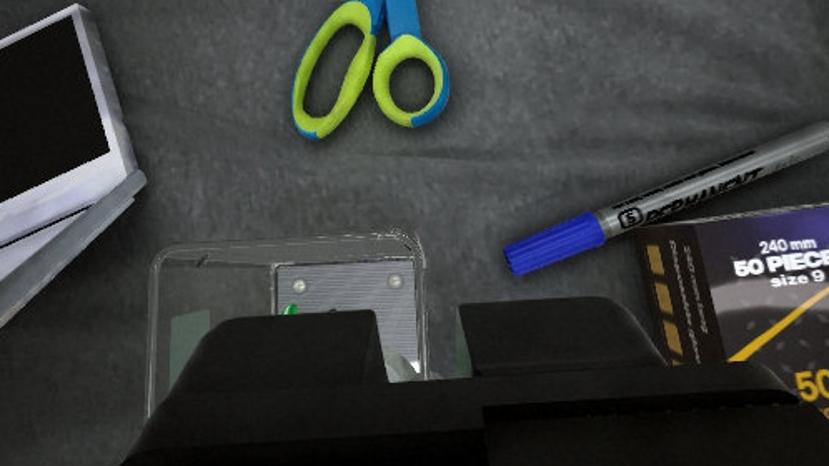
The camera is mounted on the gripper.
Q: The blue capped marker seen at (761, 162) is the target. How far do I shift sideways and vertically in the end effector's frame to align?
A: 15.6 centimeters to the right / 5.5 centimeters up
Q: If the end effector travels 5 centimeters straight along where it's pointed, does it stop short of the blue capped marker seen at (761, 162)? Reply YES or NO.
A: YES
